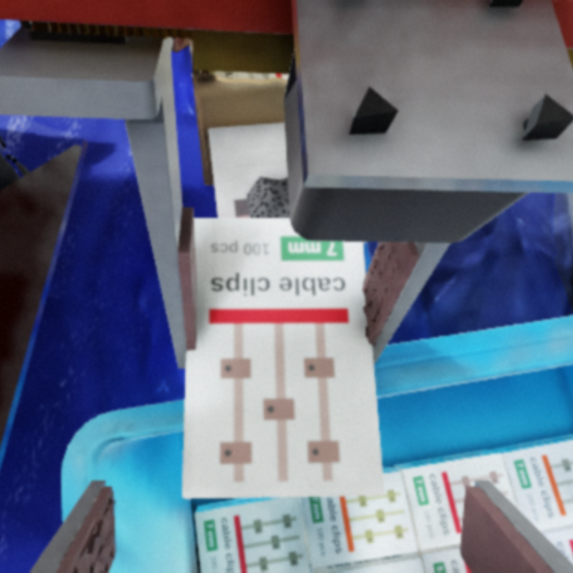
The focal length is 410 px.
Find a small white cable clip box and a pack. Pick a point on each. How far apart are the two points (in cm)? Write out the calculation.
Small white cable clip box: at (243, 388), depth ≈ 13.3 cm
Pack: at (533, 469), depth ≈ 38.2 cm
Gap in the image plane ≈ 29.7 cm
Depth gap = 38.2 - 13.3 = 24.9 cm
Straight-line distance = √(gap in the image plane² + depth gap²) = √(29.7² + 24.9²) = 38.8 cm
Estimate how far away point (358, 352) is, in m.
0.137
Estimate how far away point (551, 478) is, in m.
0.380
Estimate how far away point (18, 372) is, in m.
0.297
